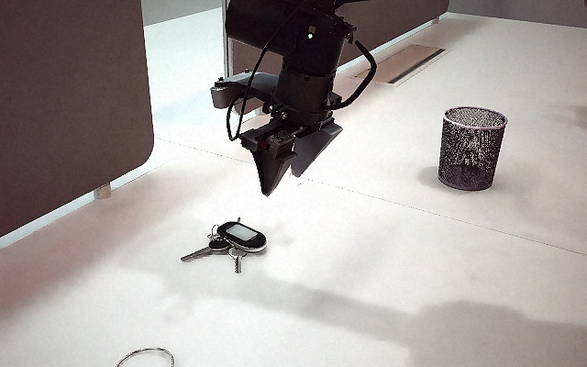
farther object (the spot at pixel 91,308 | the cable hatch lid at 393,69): The cable hatch lid at 393,69.
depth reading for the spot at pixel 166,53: 60.5 in.
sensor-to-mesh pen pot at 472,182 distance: 34.2 in.
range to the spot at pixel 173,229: 30.2 in.
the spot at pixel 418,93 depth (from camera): 50.6 in.
